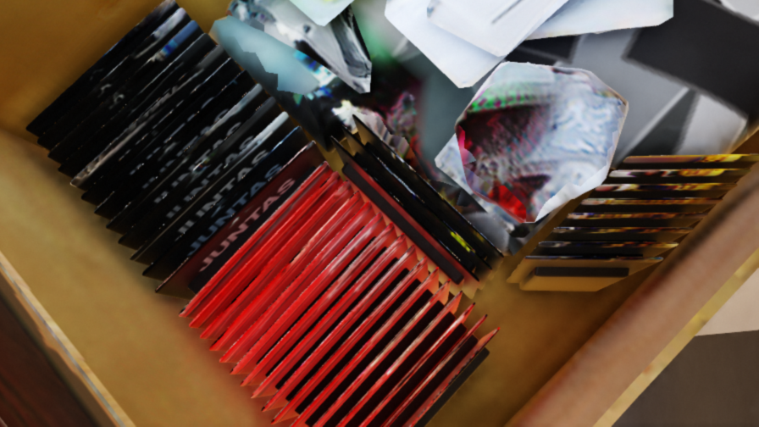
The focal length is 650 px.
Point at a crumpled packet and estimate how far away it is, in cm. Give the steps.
Position in the image: (563, 120)
Opposite edges: (491, 203), (588, 71)
Size in pixels = √((588 − 491)² + (203 − 71)²) = 164 px
True size ≈ 9.2 cm
Distance from the camera = focal length × true size ÷ size in pixels = 650 × 9.2 ÷ 164 = 36.5 cm
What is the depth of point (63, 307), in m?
0.313
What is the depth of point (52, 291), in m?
0.317
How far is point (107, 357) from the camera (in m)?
0.308
